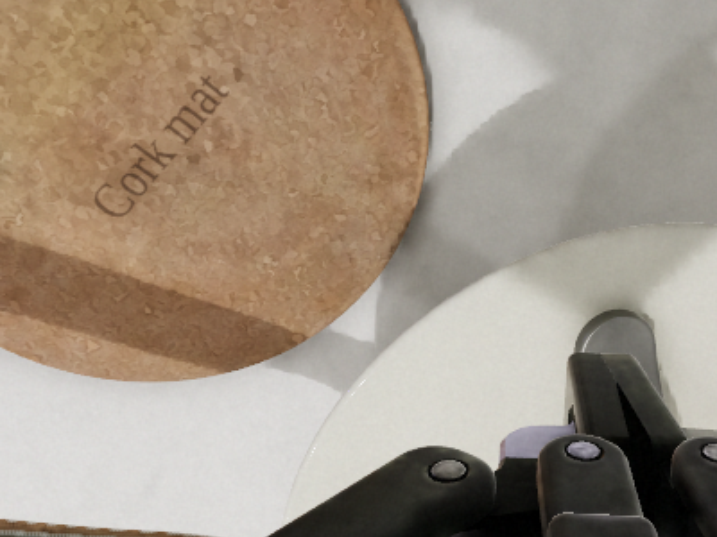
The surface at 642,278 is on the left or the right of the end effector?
Right.
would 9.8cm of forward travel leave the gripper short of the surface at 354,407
No.
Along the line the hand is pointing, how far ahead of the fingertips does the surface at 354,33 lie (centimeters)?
14.5cm.
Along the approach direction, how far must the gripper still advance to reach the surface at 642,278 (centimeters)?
6.4cm.
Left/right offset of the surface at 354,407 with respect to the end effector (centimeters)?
Left 5.2cm.
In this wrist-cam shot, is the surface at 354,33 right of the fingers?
No.
